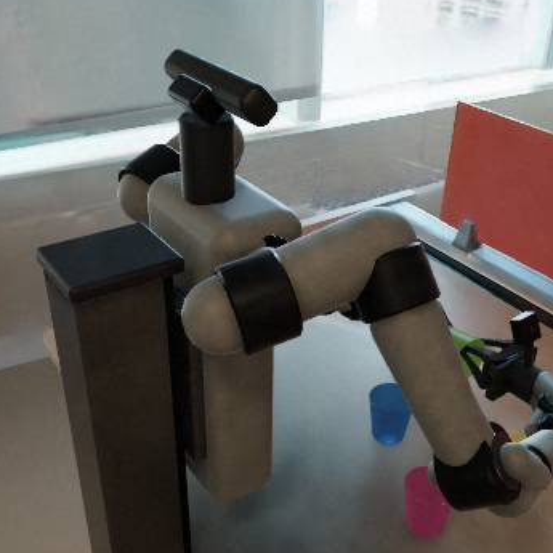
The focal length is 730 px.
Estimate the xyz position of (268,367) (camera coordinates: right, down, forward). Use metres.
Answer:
(-0.010, 0.112, 0.892)

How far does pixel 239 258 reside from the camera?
77.2 centimetres

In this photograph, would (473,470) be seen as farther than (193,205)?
No

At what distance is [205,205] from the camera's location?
810 millimetres

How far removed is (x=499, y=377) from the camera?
43.76 inches

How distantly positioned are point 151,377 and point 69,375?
0.096 meters

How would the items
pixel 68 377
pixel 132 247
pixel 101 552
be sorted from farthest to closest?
1. pixel 101 552
2. pixel 68 377
3. pixel 132 247

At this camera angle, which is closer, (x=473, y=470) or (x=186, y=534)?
(x=473, y=470)

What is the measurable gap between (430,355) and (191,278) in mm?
284

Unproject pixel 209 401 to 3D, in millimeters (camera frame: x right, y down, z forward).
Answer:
(-81, 150, 881)

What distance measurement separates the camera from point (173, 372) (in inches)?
34.10

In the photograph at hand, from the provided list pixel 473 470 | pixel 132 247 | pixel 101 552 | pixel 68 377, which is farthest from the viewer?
pixel 101 552

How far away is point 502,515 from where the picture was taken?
0.811 m

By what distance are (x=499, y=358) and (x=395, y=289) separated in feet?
1.548

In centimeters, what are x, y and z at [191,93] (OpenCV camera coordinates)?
(-8.6, -18.6, 74.9)

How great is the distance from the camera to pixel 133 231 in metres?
0.839

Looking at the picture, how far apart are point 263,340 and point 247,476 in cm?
31.5

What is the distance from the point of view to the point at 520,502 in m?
0.796

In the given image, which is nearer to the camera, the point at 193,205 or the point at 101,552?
the point at 193,205

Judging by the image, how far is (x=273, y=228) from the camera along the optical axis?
78.8 cm

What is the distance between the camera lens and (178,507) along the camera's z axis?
961 millimetres

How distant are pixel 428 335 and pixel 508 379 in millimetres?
448

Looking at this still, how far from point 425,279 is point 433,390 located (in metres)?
0.113
